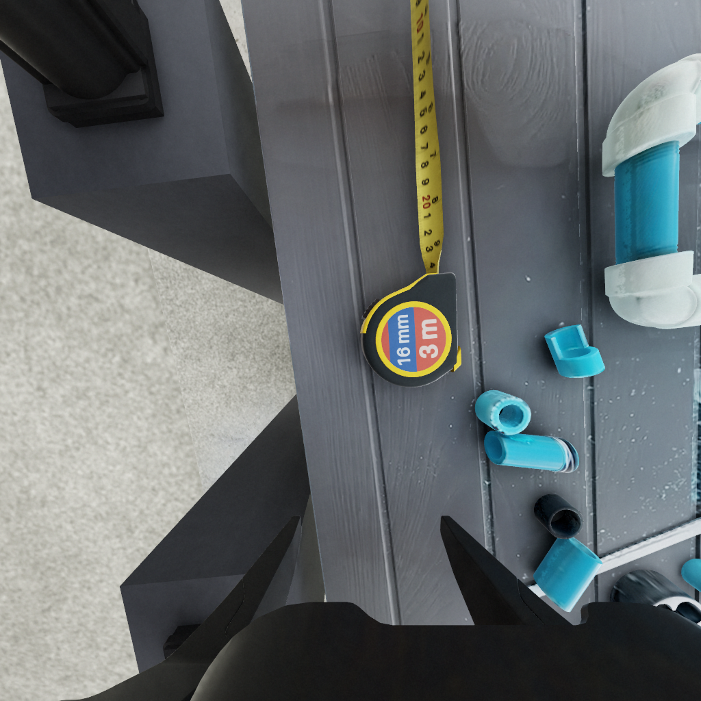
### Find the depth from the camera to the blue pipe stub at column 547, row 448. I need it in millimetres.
About 135 mm

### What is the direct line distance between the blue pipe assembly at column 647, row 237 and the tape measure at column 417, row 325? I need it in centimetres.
About 13.8 cm

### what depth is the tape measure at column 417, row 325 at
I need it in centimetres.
About 11.4 cm

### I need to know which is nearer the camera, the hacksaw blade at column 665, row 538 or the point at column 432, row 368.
The point at column 432, row 368

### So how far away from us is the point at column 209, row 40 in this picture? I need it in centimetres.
About 13.5 cm

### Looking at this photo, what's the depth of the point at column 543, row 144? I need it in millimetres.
About 137 mm

